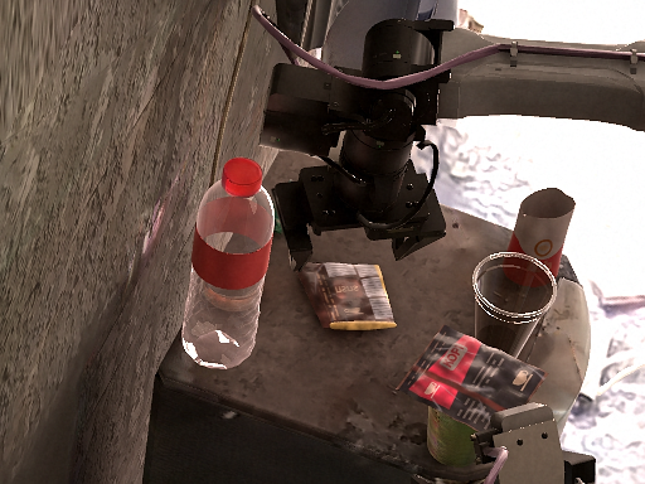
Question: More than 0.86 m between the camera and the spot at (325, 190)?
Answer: yes

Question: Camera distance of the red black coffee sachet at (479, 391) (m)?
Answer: 2.07 m

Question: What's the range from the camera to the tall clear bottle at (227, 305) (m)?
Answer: 2.10 m

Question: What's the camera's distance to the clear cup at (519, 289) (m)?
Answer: 2.20 m

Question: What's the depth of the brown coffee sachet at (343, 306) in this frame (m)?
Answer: 2.22 m

